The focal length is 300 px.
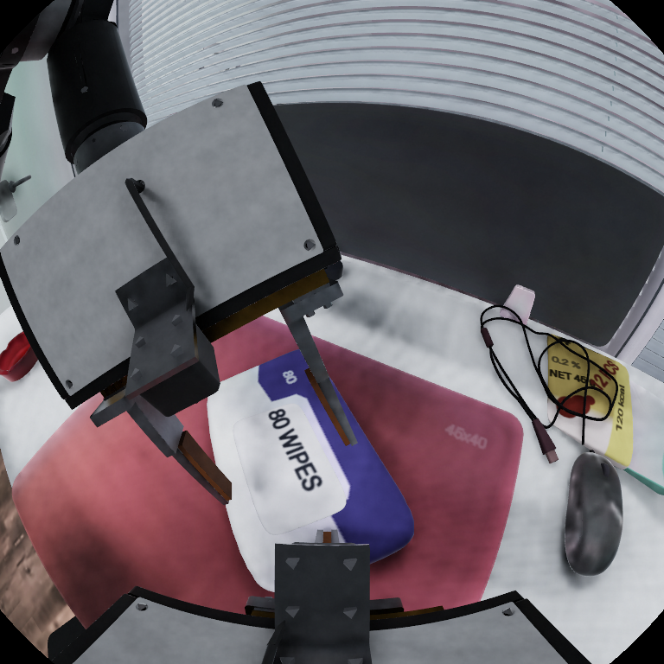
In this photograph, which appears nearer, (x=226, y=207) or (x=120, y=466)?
(x=226, y=207)

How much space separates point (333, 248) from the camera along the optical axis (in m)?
0.111

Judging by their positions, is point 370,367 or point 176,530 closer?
point 176,530

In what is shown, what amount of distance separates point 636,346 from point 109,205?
1.997 ft

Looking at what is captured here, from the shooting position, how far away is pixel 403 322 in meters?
0.374

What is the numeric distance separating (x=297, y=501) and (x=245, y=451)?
55mm

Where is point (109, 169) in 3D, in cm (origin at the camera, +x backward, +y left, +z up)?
(-7.9, 8.4, 6.1)

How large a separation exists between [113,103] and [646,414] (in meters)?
0.552

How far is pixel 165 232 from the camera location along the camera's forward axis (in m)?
0.093

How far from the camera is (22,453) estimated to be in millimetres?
200

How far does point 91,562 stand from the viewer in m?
0.142

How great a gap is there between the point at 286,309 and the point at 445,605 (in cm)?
23.5

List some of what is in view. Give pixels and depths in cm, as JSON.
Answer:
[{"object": "dark grey computer mouse", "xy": [590, 509], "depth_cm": 15.4}]

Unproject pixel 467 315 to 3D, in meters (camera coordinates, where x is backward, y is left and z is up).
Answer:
(-0.386, -0.188, 0.023)

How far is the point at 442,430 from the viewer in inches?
10.17

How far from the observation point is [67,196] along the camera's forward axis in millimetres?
76

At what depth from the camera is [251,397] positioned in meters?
0.246

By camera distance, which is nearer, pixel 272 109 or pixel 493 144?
pixel 272 109
